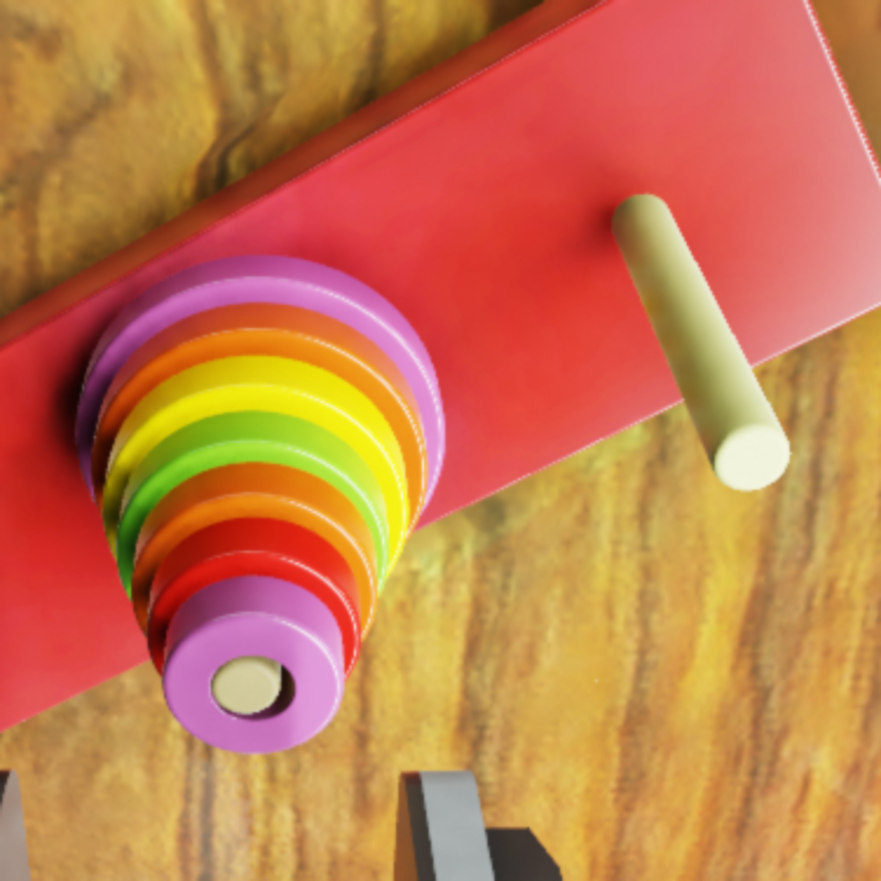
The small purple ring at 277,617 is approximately 2.0 centimetres in width.
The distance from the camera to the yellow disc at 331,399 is 18.9 centimetres.
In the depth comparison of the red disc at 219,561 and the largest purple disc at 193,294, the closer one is the red disc.
